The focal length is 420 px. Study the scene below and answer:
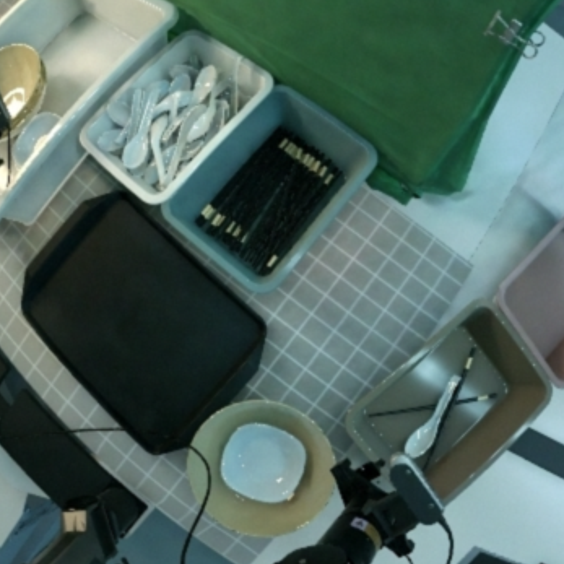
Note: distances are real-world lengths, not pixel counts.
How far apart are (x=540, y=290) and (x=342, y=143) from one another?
466 mm

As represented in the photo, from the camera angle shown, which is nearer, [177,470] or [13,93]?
[177,470]

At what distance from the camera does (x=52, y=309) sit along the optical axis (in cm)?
69.9

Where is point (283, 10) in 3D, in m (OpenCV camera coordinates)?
(-0.005, -0.355, 0.473)

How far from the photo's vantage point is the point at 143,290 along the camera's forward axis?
2.307 ft

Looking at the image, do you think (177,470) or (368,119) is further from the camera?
(177,470)

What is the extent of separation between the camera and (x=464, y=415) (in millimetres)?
663

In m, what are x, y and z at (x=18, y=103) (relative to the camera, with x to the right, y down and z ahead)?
(-0.577, -0.366, 0.726)

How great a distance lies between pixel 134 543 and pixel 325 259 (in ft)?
4.471

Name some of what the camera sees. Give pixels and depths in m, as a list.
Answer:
- grey white box [176, 52]: 0.697 m
- large yellow bowl [280, 520]: 0.592 m
- blue grey box [278, 109]: 0.701 m
- small white bowl [254, 473]: 0.642 m
- black tray [99, 311]: 0.698 m

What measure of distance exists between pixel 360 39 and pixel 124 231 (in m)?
0.511

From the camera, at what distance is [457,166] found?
58.5cm

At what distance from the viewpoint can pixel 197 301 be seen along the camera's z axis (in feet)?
2.295

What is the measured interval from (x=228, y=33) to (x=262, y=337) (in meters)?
0.517

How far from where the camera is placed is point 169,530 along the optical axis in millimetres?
1332

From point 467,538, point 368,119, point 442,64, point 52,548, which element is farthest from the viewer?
point 467,538

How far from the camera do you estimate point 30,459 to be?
65.0 cm

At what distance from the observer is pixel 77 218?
69.4 centimetres
